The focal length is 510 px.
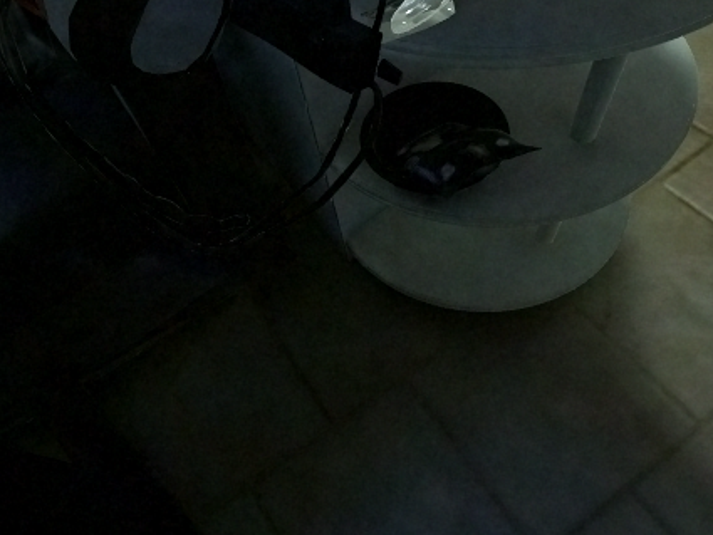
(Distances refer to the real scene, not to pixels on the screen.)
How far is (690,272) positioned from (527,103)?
1.543 feet

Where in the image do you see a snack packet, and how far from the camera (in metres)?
(450, 161), 0.568 metres

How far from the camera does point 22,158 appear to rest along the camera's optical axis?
677 millimetres

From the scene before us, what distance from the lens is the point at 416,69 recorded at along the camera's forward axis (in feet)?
2.39

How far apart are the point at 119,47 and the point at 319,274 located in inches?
32.00

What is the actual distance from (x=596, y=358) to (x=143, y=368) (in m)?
0.80

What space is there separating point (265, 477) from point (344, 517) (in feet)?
0.45

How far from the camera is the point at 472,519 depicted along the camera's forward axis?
0.84m

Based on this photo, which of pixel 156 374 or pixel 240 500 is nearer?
pixel 240 500

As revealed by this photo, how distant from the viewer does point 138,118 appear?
0.62 meters

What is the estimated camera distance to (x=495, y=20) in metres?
0.43

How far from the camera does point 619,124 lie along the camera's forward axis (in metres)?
0.69

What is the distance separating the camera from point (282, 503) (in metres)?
0.86

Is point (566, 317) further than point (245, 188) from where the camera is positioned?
Yes

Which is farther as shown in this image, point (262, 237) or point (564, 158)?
point (564, 158)

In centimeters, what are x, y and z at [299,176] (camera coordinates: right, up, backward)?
(-11.5, 17.9, -97.0)

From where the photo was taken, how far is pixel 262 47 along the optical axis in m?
0.66

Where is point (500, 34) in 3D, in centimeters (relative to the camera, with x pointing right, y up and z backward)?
(11.7, 19.5, -41.9)
